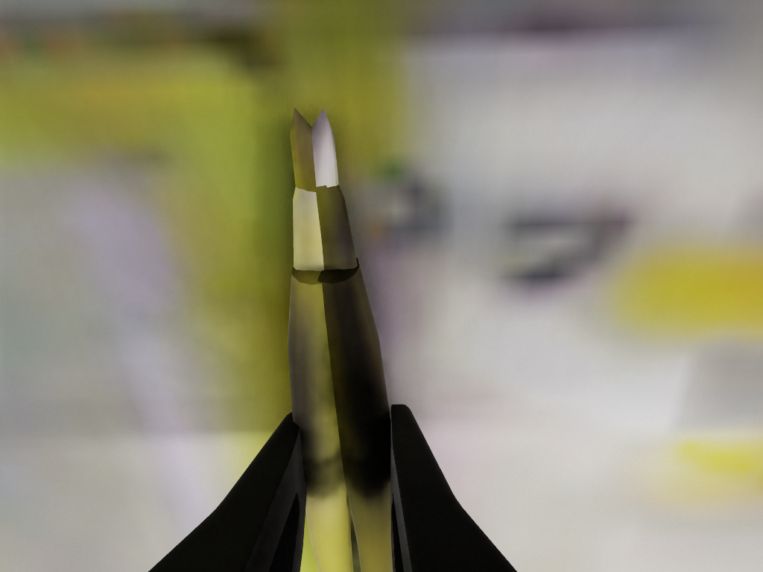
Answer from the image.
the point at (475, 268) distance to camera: 4.3 inches
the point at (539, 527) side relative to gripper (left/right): Right
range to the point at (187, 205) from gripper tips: 2.1 inches
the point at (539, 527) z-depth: 5.8 inches
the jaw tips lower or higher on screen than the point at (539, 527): Higher
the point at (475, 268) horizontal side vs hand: Right
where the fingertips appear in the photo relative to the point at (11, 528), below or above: Above
